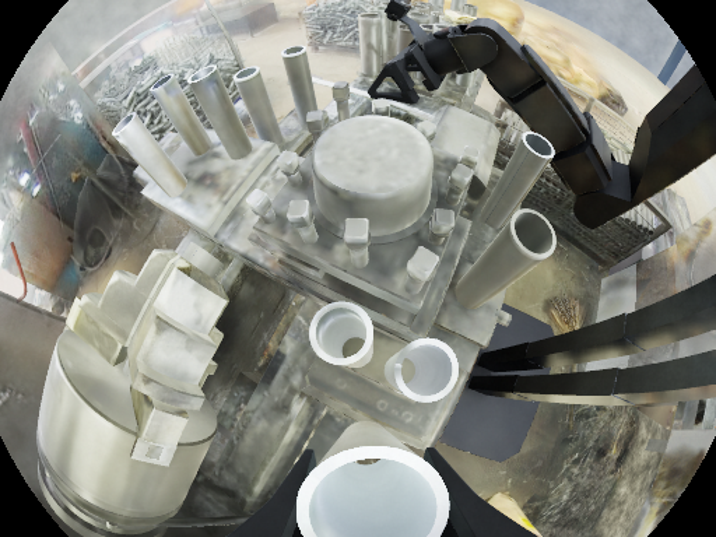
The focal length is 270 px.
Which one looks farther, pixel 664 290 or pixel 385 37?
pixel 664 290

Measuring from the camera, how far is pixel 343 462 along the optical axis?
0.064m

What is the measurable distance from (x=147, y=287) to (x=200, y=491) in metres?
0.358

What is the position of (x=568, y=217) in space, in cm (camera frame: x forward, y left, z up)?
(115.8, -114.9, 27.9)

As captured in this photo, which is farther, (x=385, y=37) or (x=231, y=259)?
(x=385, y=37)

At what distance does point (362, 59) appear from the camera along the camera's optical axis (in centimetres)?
54.2

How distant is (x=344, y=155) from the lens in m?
0.177

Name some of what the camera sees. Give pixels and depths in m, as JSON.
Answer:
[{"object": "steel tube", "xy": [526, 227], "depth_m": 0.211}]

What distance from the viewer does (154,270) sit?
204 mm

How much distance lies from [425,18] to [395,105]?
10.04 inches

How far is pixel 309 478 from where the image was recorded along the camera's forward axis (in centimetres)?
6.1

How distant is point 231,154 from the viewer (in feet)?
1.297

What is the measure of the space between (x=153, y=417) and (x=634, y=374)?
547mm

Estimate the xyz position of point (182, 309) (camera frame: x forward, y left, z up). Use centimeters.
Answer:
(20.0, 15.2, -3.6)

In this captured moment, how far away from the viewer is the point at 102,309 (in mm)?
176

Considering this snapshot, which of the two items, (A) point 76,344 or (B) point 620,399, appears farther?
(B) point 620,399

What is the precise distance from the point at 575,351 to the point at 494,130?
0.446 m

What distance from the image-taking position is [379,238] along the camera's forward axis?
19.8 cm
